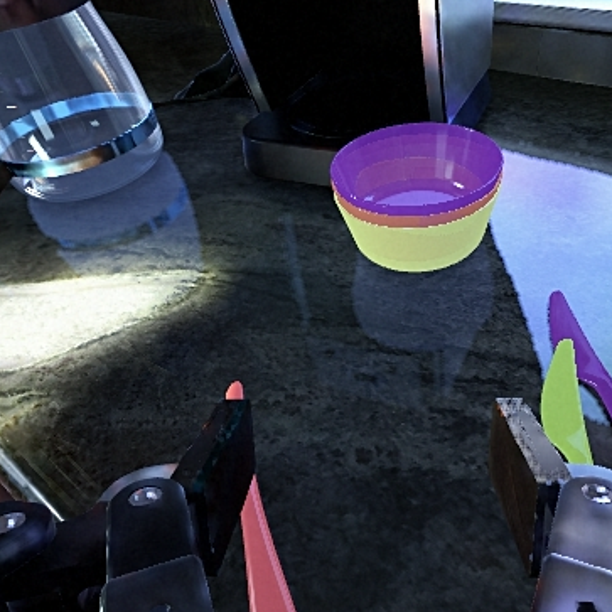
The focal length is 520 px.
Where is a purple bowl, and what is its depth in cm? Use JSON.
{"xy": [386, 167], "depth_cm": 41.3}
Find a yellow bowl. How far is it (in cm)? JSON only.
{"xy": [415, 245], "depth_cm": 34.4}
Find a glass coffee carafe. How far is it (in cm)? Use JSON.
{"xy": [29, 63], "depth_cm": 42.2}
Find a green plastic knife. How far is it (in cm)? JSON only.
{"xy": [560, 408], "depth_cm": 27.6}
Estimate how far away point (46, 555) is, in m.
0.081
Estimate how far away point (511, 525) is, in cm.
11.2
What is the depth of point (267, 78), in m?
0.497
